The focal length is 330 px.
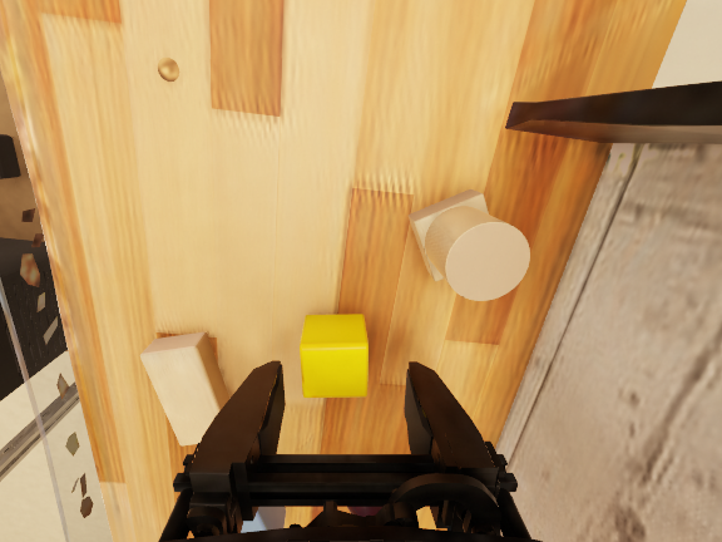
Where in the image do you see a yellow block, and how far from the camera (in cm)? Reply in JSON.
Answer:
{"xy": [341, 364], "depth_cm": 14.5}

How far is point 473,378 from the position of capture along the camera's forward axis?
0.19 meters

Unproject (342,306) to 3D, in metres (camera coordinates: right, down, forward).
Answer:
(-0.010, 0.018, 0.169)

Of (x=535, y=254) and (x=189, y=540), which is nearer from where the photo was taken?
(x=189, y=540)

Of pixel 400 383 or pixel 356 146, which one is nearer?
pixel 356 146

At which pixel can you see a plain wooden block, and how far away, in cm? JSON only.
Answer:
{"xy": [186, 388], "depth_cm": 16.1}

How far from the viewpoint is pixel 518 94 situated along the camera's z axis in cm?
13.9

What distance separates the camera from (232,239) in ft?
0.50

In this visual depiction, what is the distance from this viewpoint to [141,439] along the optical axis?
0.19m

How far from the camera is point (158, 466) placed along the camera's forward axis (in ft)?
0.66

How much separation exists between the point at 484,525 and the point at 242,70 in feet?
0.56

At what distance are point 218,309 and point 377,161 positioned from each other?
0.11 meters

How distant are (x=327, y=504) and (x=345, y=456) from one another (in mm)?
18

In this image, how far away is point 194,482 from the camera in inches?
3.41

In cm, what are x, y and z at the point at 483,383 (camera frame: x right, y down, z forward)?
(6.9, 6.4, 19.3)

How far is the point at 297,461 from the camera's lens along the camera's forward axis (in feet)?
0.33

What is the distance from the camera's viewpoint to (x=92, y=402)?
18.0 cm

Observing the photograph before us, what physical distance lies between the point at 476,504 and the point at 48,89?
0.21 metres
